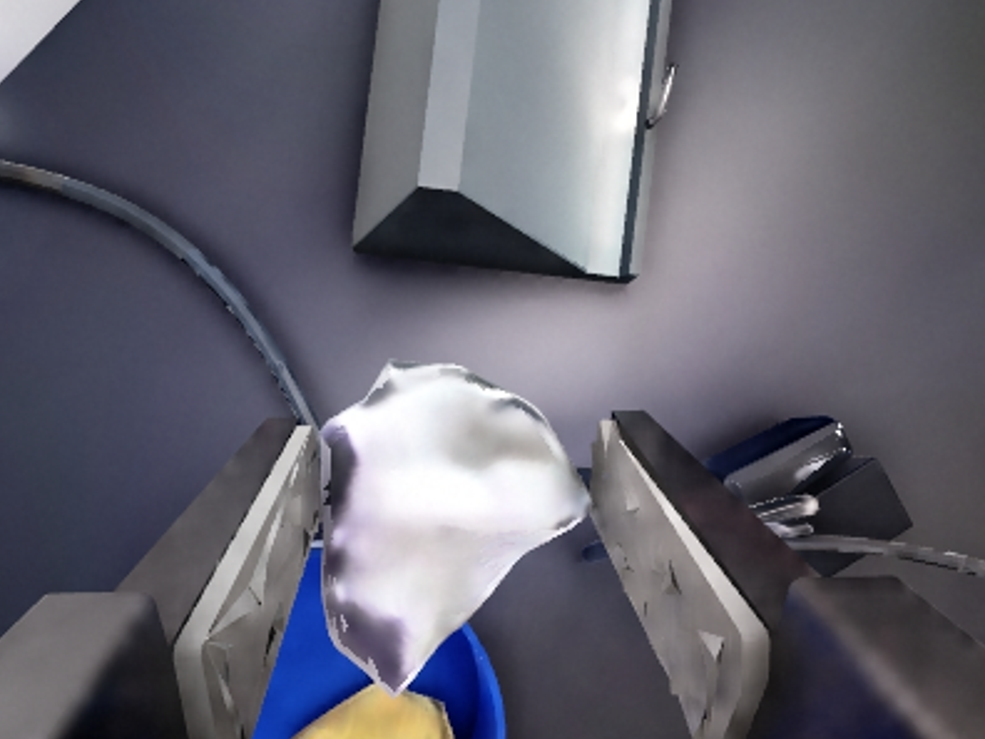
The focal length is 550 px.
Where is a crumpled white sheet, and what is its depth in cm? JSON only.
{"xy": [506, 483], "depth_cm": 7.1}
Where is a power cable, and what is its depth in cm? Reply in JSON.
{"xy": [961, 561], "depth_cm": 10.8}
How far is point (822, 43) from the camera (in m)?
0.160
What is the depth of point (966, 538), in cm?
15.9
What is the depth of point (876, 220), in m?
0.160
